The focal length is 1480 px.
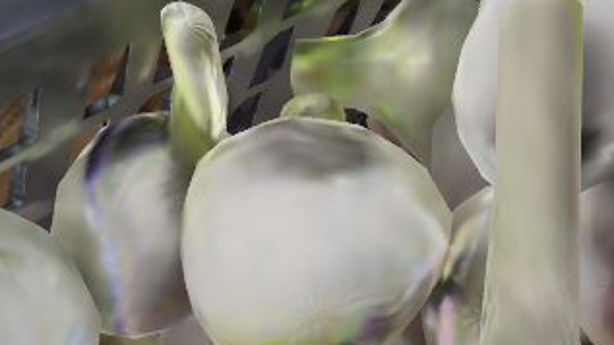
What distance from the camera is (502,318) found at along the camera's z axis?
0.722 ft

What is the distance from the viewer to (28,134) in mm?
288

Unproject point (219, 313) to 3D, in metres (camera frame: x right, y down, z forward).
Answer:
(-0.015, 0.024, 0.248)

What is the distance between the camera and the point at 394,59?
0.306m

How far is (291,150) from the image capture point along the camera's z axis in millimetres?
246

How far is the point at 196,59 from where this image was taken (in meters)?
0.240

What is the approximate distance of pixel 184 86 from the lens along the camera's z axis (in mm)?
249

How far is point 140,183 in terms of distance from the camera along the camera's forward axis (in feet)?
0.906

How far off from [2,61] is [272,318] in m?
0.061

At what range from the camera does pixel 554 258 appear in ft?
0.723

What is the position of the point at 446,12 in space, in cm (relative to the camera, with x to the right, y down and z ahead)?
(2.8, -3.2, 29.9)

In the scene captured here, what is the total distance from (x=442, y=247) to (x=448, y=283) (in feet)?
0.040

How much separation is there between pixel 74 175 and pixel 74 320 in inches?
1.47

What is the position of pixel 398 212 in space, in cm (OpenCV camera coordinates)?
(1.5, 0.7, 24.5)

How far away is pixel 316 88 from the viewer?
31.4 centimetres
